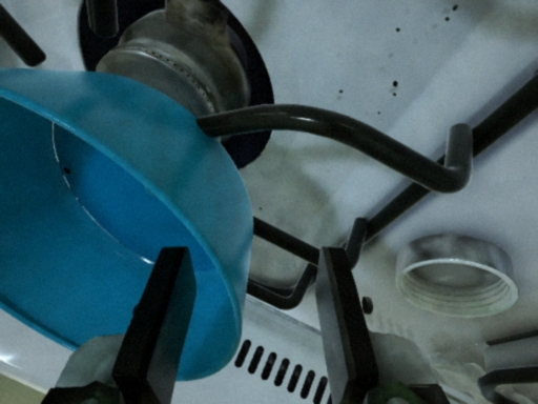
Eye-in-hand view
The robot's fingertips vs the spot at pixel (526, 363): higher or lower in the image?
higher
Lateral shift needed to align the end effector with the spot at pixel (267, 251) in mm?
right: 3 mm
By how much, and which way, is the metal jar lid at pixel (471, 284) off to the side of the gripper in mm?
right: 98 mm
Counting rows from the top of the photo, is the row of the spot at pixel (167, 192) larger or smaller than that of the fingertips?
smaller
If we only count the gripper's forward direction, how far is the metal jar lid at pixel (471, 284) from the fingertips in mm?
around 25 mm
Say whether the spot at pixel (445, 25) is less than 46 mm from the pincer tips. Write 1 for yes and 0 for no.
0
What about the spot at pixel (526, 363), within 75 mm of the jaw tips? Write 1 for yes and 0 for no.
0
